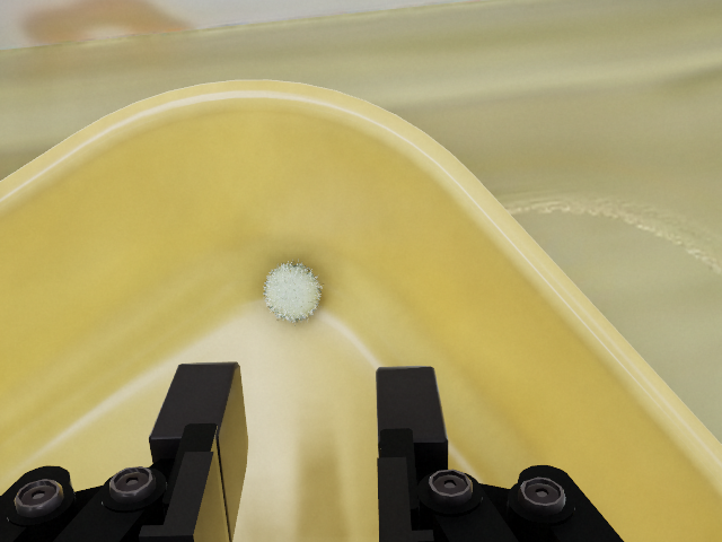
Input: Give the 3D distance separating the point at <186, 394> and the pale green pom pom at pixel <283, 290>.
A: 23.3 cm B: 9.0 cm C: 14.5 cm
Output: B
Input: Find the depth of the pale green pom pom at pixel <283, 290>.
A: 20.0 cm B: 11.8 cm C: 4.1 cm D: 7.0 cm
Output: A
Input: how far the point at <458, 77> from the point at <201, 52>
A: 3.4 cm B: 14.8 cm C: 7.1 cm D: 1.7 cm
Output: C
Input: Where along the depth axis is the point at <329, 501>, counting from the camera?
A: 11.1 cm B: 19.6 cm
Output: B
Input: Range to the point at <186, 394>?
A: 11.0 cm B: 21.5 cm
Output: A
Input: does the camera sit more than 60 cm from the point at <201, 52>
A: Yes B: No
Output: B
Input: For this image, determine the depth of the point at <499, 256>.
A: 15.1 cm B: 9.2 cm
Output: A
